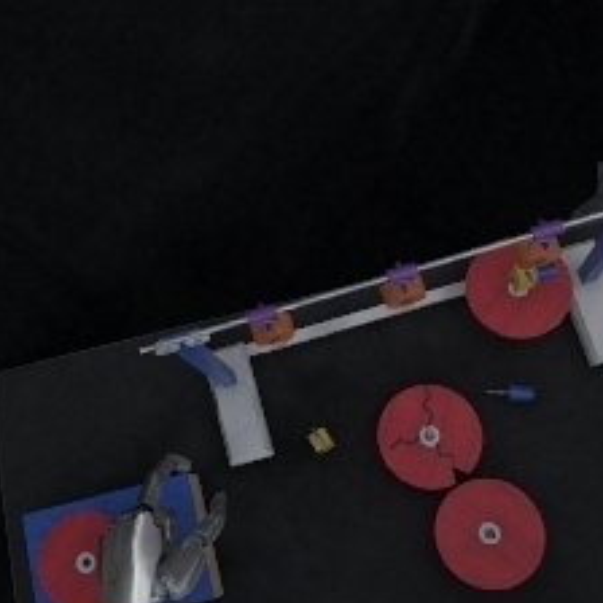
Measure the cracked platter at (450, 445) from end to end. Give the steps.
True size ≈ 12.3 cm
Endpoints: (429, 385), (429, 489)
Size in the image = 489 − 385 = 104 px
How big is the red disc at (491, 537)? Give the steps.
True size ≈ 12.3 cm
Endpoints: (491, 479), (491, 589)
Size in the image = 589 − 479 = 110 px
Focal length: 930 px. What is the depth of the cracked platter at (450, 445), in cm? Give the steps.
Depth = focal length × true size ÷ size in the image = 930 × 12.3 ÷ 104 = 110.0 cm
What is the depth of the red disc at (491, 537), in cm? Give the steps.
Depth = focal length × true size ÷ size in the image = 930 × 12.3 ÷ 110 = 104.0 cm
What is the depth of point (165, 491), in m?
1.154
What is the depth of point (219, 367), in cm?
109.4
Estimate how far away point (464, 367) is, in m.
1.187
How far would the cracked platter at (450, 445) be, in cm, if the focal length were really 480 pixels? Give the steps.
Depth = focal length × true size ÷ size in the image = 480 × 12.3 ÷ 104 = 56.8 cm
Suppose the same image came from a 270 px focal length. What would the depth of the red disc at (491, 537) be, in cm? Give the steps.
Depth = focal length × true size ÷ size in the image = 270 × 12.3 ÷ 110 = 30.2 cm
